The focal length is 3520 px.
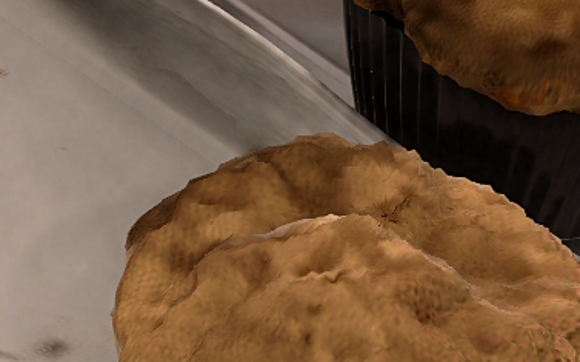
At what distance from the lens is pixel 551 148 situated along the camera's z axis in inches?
24.26

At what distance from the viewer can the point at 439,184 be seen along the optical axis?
0.526 metres

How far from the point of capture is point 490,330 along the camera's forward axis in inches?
19.12

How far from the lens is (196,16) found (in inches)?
25.57

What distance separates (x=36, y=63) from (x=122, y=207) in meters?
0.056

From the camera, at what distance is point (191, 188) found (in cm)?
50.9

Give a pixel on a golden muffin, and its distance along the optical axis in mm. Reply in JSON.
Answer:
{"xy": [551, 42], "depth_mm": 599}

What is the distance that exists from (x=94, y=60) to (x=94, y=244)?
7.3 centimetres

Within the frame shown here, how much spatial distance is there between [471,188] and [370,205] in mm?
22

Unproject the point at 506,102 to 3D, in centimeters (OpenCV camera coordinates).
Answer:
(3.7, -1.3, 60.2)

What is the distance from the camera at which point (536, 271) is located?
513 millimetres

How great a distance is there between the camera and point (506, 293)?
0.504 meters

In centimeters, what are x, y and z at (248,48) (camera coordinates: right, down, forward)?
(-0.8, -2.4, 64.0)

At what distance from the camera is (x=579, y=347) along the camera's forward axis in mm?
497
